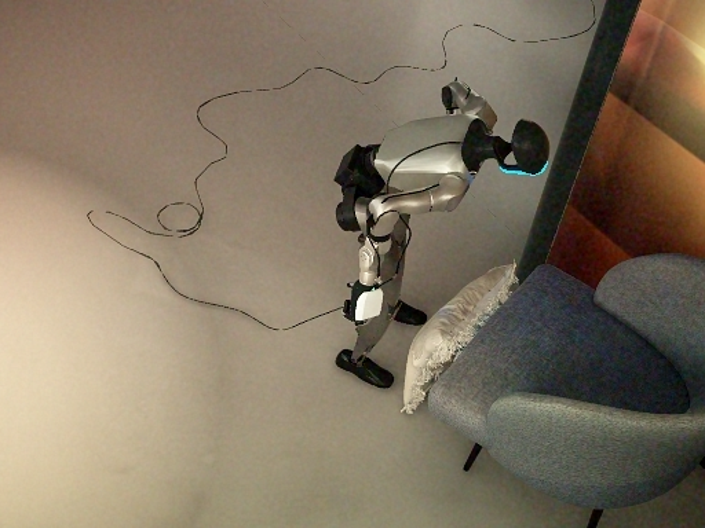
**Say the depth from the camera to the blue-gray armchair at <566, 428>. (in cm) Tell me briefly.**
Approximately 228 centimeters.

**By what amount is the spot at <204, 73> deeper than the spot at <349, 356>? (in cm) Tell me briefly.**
Approximately 104 centimeters.

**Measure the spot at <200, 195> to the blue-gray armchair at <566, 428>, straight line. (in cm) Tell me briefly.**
Somewhere around 185 centimeters.

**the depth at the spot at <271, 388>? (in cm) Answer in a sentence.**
I'd estimate 305 centimeters.

